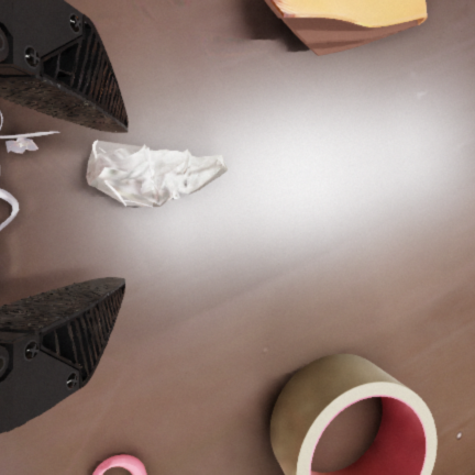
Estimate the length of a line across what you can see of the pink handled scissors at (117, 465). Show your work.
True size ~ 2.3 cm
Opposite edges: (100, 465), (142, 465)
Size in pixels = 142 - 100 = 42 px
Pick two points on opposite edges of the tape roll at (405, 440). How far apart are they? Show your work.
True size ~ 9.7 cm
Opposite edges: (272, 414), (431, 414)
Size in pixels = 431 - 272 = 159 px
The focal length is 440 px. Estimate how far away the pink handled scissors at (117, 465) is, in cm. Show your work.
Depth = focal length * true size / size in pixels = 440 * 2.3 / 42 = 24.1 cm
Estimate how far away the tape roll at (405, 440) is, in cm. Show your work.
Depth = focal length * true size / size in pixels = 440 * 9.7 / 159 = 26.8 cm
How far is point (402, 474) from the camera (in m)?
0.278
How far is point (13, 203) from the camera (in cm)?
22.5
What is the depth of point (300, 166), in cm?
28.0
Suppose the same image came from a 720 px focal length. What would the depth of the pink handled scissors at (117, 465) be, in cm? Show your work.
Depth = focal length * true size / size in pixels = 720 * 2.3 / 42 = 39.4 cm
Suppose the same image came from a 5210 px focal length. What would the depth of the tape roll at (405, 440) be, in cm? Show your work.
Depth = focal length * true size / size in pixels = 5210 * 9.7 / 159 = 317.8 cm
